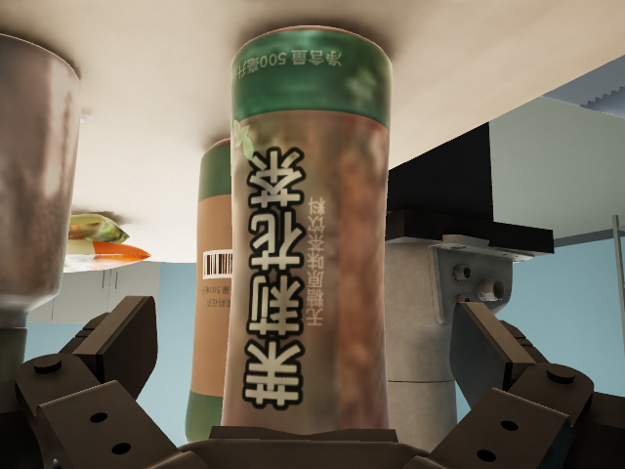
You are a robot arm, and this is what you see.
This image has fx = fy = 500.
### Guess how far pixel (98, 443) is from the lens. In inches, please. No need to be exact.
Pixel (98, 443) sits about 3 inches away.

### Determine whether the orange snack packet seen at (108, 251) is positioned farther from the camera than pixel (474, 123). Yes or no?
Yes

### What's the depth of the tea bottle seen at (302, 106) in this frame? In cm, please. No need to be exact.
Roughly 17 centimetres from the viewpoint.

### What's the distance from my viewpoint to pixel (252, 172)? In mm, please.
Estimated at 173 millimetres.

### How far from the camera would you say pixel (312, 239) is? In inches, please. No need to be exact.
The camera is 6 inches from pixel (312, 239).

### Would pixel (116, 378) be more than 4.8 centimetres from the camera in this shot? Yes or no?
Yes

